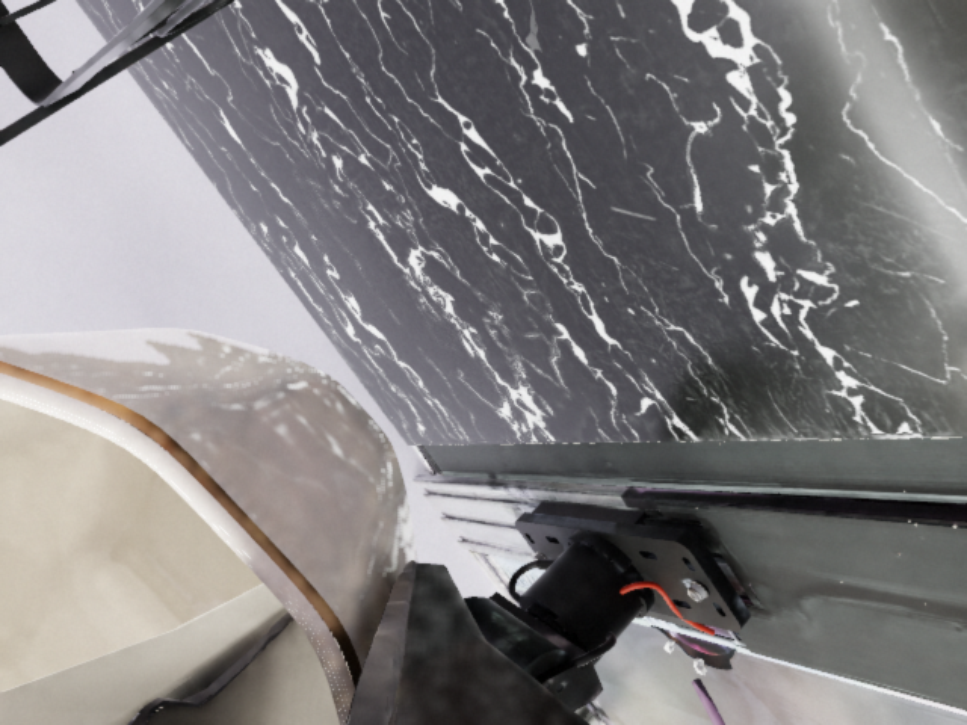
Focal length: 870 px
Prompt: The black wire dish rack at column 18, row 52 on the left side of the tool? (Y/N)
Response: Y.

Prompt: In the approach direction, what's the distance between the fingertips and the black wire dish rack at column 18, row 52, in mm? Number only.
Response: 279

